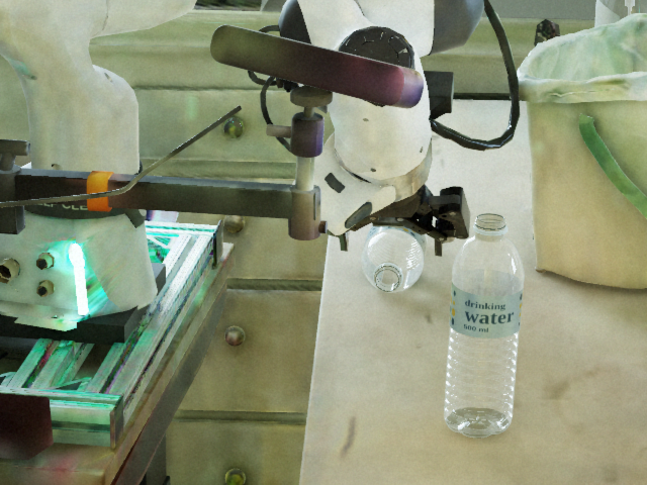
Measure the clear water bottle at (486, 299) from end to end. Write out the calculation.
Real size: about 19.2 cm
Edges: (478, 438), (492, 213)
Apparent size = sqrt((492 - 478)^2 + (438 - 213)^2) = 225 px
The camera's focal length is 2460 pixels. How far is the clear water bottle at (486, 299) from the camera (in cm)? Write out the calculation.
Distance from the camera = focal length * real size / apparent size = 2460 * 19.2 / 225 = 209.9 cm
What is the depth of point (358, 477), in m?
2.028
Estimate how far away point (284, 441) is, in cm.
351.5
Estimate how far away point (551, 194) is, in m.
2.397
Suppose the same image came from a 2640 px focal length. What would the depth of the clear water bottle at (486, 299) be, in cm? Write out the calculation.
Distance from the camera = focal length * real size / apparent size = 2640 * 19.2 / 225 = 225.3 cm
